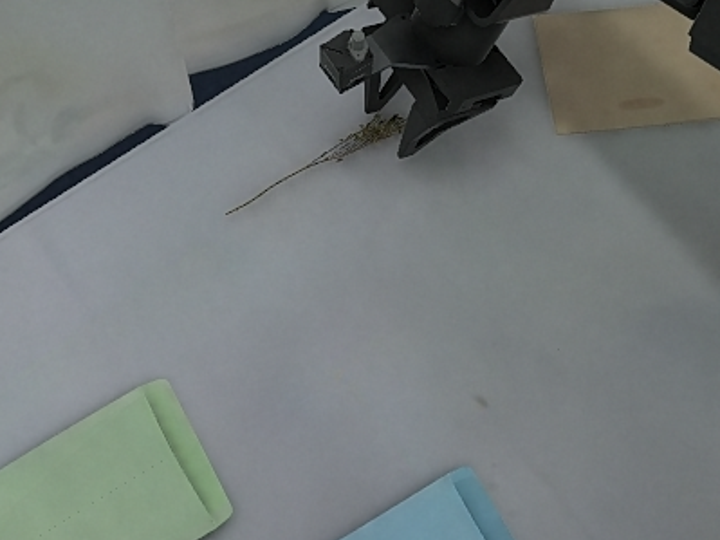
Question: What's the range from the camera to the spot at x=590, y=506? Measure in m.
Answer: 0.714 m

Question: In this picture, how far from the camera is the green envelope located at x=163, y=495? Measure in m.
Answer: 0.697 m

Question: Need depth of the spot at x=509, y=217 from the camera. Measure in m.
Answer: 0.787 m

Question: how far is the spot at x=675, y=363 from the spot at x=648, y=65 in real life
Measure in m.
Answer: 0.240 m

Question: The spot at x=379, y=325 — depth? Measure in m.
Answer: 0.757 m

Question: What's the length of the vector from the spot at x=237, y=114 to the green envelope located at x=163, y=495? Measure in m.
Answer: 0.296 m

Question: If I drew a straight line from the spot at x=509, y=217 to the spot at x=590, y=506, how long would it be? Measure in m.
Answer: 0.216 m

